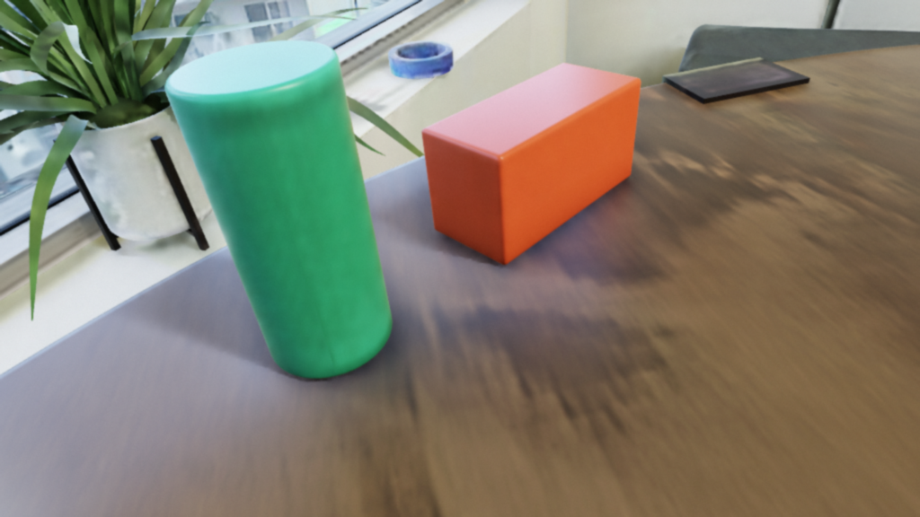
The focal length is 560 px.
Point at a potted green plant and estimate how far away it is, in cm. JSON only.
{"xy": [125, 195], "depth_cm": 46.7}
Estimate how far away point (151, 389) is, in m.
0.122
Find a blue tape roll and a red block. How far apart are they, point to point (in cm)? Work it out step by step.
Blue tape roll: pixel (405, 64), depth: about 83.3 cm
Red block: pixel (554, 116), depth: about 14.2 cm
Gap across the image: about 27.4 cm
Depth gap = 83.3 - 14.2 = 69.1 cm
Total distance = sqrt(gap across the image^2 + depth gap^2) = sqrt(27.4^2 + 69.1^2) = 74.3 cm
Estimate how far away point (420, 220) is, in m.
0.168
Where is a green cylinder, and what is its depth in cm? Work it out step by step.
Pixel: (324, 276)
Edges: (240, 46), (367, 362)
Apparent span = sqrt((367 - 240)^2 + (362 - 46)^2) = 341 px
Physical span: about 6.6 cm
Distance from the camera = focal length * physical span / apparent span = 560 * 6.6 / 341 = 10.8 cm
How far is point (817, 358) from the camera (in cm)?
11.4
